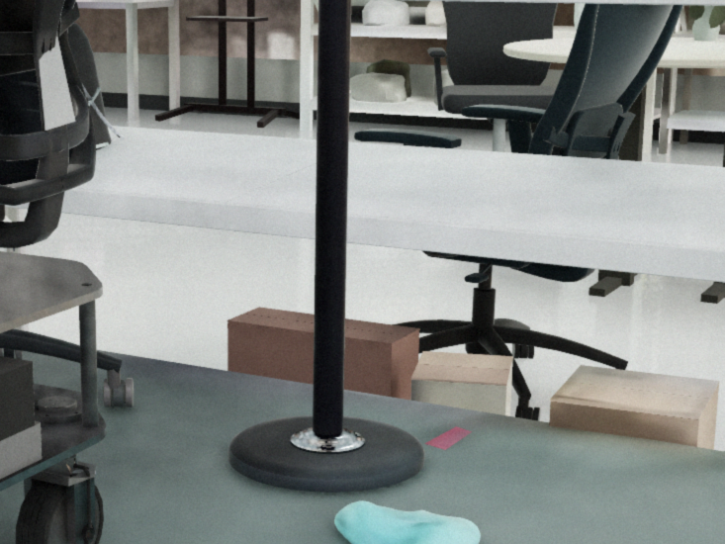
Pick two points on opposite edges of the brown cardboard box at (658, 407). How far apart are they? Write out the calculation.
Actual span ≈ 28.8 cm
Endpoints: (553, 395), (716, 415)
Span in pixels = √((716 - 553)² + (415 - 395)²) = 164 px
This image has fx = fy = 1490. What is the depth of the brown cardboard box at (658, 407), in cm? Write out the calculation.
Distance = focal length · actual span / span in pixels = 1490 · 28.8 / 164 = 261.7 cm
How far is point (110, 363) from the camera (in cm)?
260.4
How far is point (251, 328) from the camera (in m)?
3.40
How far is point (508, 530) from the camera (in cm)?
208.3
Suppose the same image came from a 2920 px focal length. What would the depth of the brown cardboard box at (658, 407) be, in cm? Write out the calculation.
Distance = focal length · actual span / span in pixels = 2920 · 28.8 / 164 = 512.8 cm
